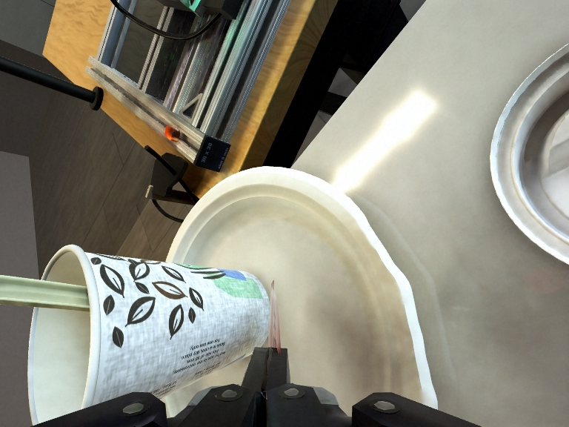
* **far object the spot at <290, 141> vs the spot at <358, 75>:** the spot at <358, 75>
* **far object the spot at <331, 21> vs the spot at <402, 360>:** the spot at <331, 21>
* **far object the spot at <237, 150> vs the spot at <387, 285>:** the spot at <237, 150>
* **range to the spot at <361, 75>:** 18.0 in
